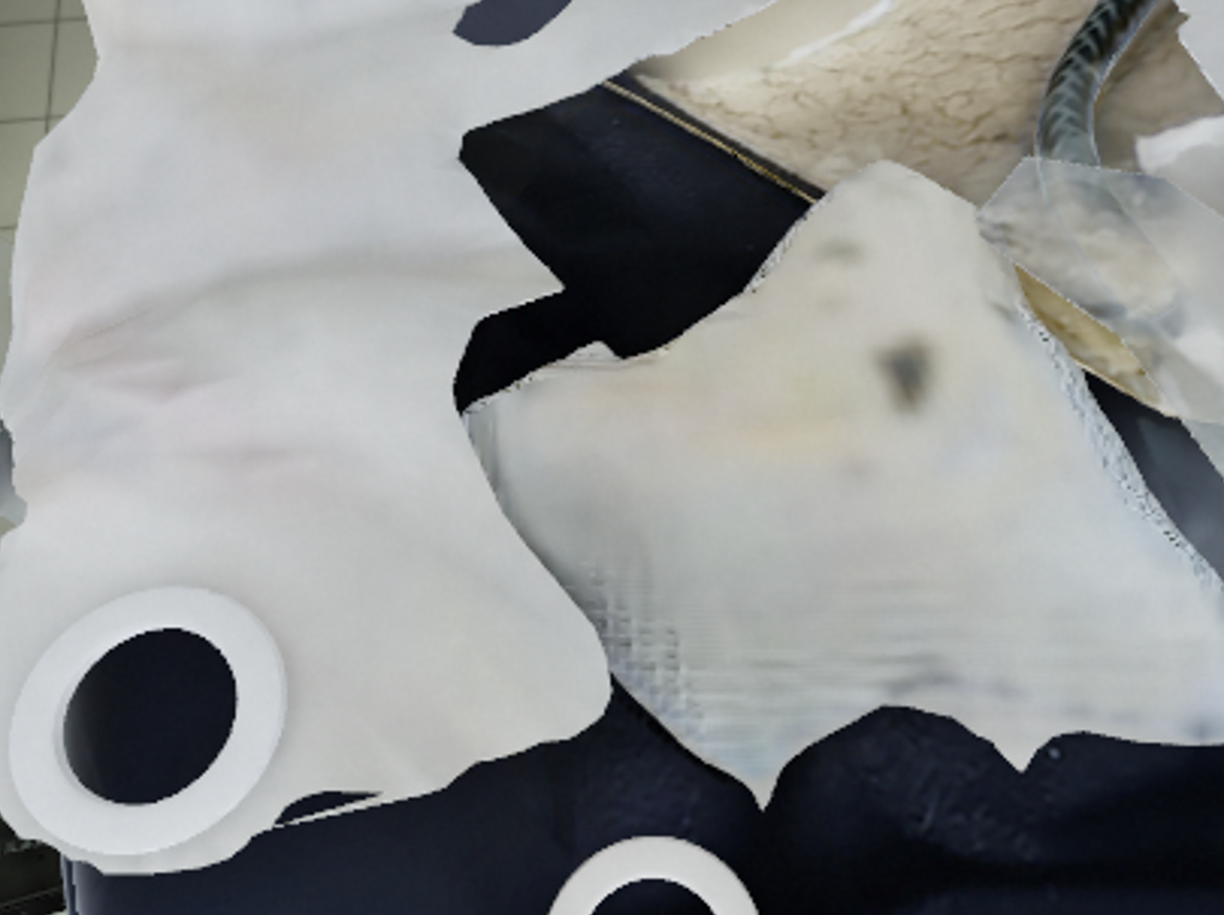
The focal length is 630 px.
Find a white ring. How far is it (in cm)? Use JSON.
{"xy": [207, 804], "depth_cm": 13.4}
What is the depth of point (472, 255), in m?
0.178
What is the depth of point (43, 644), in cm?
14.4
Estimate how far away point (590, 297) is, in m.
0.214
